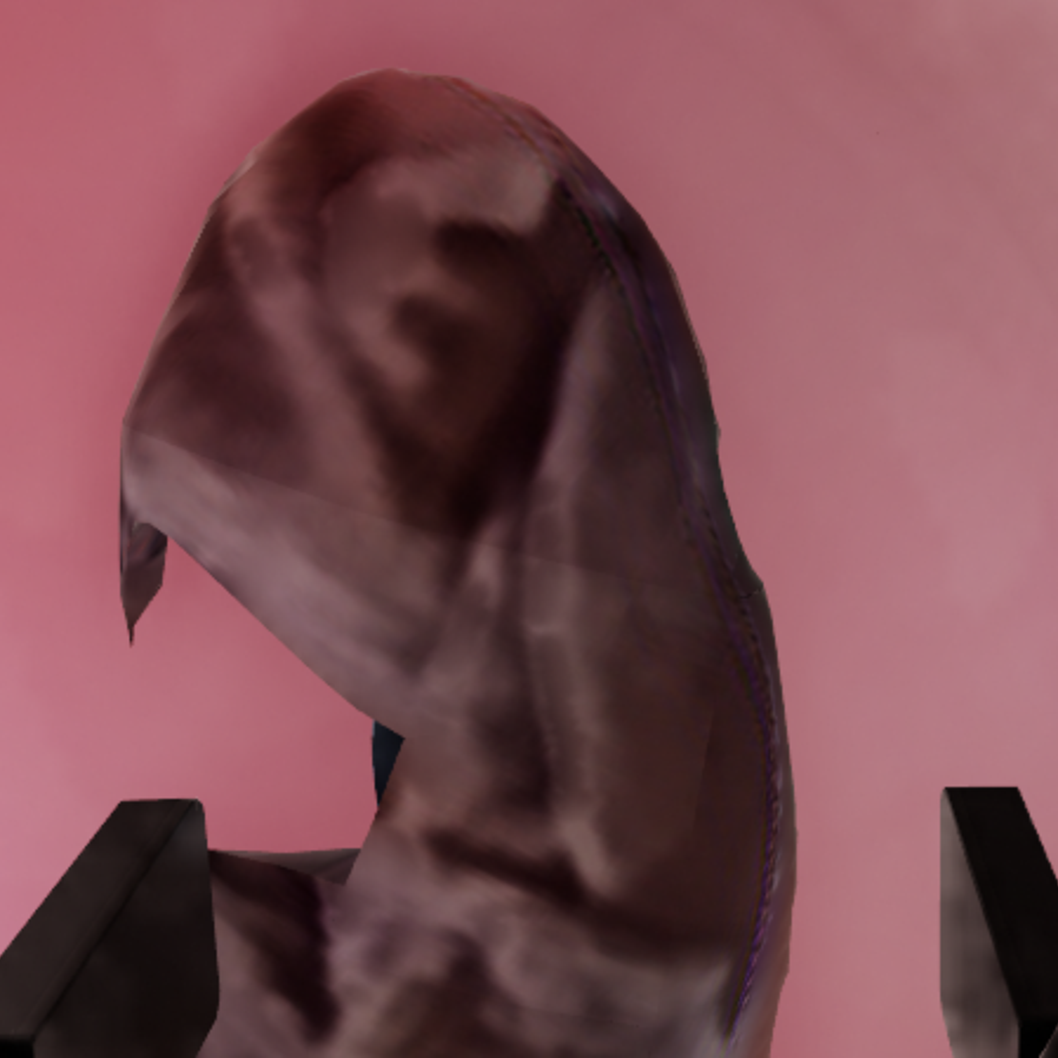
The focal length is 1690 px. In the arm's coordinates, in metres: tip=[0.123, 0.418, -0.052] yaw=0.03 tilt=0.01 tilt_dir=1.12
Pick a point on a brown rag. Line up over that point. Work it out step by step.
Brown rag: pixel (411, 521)
Where the gripper would land: (590, 806)
Gap right in the image ≈ -0.016 m
Gap up in the image ≈ 0.029 m
Image right, in the arm's axes = (cos(yaw), sin(yaw)) = (cos(0.03), sin(0.03)) = (1.000, 0.030)
Image up, in the arm's axes = (-sin(yaw), cos(yaw)) = (-0.030, 1.000)
Move = gap right × image right + gap up × image up = -0.016 × (1.000, 0.030) + 0.029 × (-0.030, 1.000) = (-0.017, 0.029) m
Goal = tip + move = (0.123, 0.418) + (-0.017, 0.029) = (0.106, 0.447) m
Length of the move = √((-0.017)² + 0.029²) = 0.034 m
Lined up to begin with (within 0.02 m)? 0.034 ≥ 0.02, so no
